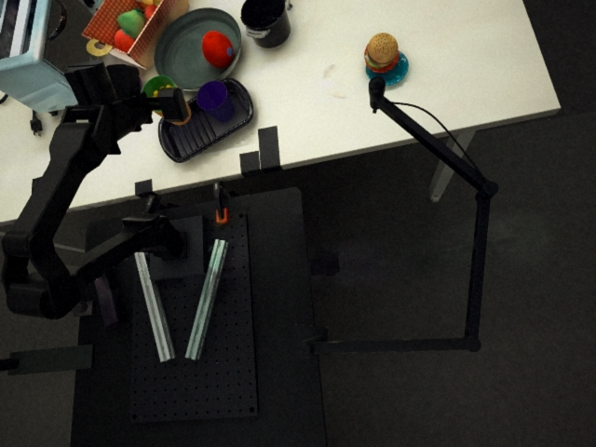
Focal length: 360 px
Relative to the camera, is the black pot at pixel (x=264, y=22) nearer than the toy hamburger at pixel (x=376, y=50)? No.
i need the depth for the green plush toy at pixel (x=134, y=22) Somewhere near 100.7 cm.
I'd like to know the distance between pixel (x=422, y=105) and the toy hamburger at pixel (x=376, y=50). 15.9 cm or so.
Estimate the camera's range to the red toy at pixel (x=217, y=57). Maybe 90.0 cm.
